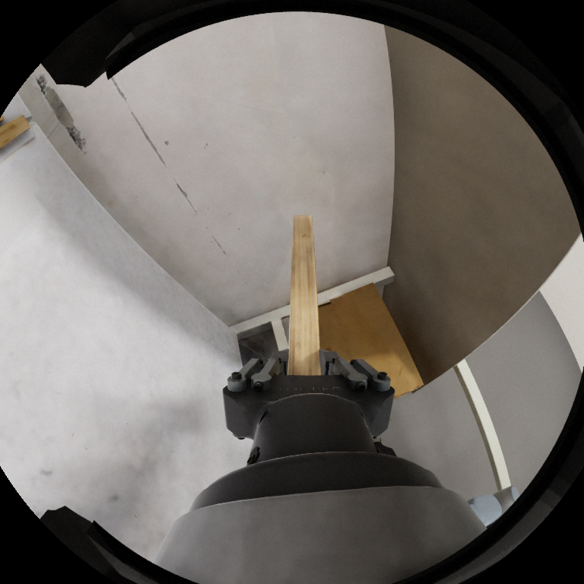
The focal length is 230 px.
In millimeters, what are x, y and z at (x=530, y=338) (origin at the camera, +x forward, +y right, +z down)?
(908, 1506, 295)

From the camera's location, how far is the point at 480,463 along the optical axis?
0.694m

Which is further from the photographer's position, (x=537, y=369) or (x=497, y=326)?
(x=537, y=369)

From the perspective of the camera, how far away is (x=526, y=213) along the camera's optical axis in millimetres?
198

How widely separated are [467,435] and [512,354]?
21.89 inches

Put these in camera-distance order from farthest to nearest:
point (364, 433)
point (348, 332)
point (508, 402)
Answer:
point (508, 402) → point (348, 332) → point (364, 433)

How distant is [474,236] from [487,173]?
0.132 metres

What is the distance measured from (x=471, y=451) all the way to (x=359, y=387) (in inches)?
52.88

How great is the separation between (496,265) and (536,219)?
13.2 cm

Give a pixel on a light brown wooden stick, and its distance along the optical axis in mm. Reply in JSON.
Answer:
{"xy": [306, 336], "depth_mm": 239}

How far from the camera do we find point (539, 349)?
0.849 m

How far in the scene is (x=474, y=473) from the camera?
0.680m

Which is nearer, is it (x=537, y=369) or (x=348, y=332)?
(x=348, y=332)

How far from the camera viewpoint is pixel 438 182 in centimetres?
37.8

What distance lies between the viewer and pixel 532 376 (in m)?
0.797

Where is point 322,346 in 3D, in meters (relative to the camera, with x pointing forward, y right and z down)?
(0.749, 0.098, 0.178)

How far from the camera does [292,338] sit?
239 mm

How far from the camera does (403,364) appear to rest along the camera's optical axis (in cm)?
63.9
